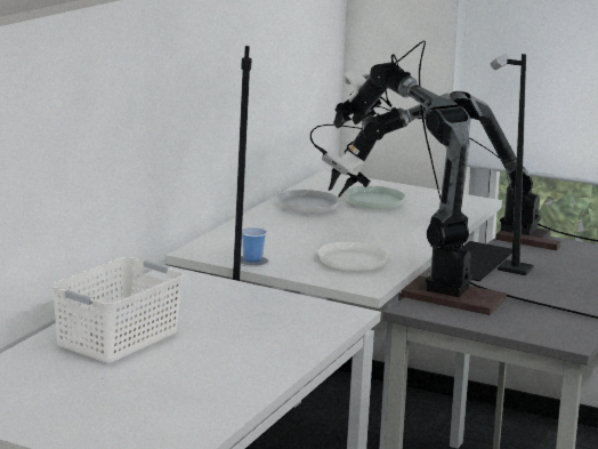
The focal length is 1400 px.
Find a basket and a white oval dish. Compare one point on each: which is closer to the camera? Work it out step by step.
Basket: pixel (81, 335), depth ≈ 296.9 cm
White oval dish: pixel (356, 259), depth ≈ 365.7 cm
Compare the depths: 296.9 < 365.7
Closer to the camera: basket
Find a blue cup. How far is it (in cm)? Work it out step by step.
Location: (250, 240)
Opposite edges: (255, 227), (255, 262)
Size in the image = 262 − 227 = 35 px
Real size ≈ 9.6 cm
Depth = focal length × real size ÷ size in the image = 1400 × 9.6 ÷ 35 = 384.0 cm
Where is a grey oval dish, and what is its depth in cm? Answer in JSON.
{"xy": [290, 199], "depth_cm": 418.2}
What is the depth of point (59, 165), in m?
3.16
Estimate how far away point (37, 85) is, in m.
3.04
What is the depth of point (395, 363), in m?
3.46
